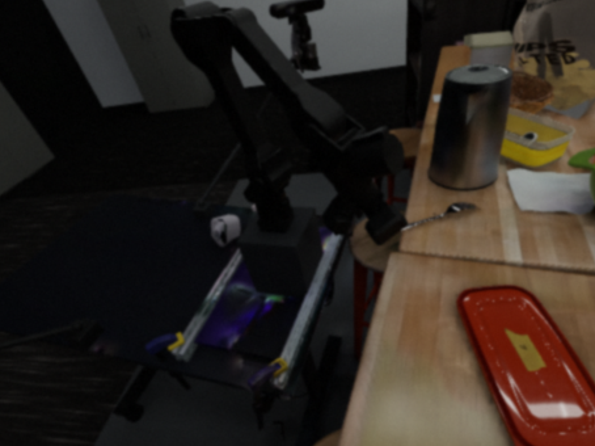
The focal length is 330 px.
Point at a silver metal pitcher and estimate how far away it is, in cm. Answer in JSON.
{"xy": [482, 88], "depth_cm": 60.2}
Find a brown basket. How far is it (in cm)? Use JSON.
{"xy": [524, 95], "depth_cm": 95.4}
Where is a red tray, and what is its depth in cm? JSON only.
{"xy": [534, 356], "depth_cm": 42.2}
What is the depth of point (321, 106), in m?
0.483
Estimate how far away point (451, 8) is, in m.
1.675
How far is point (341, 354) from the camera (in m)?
1.545
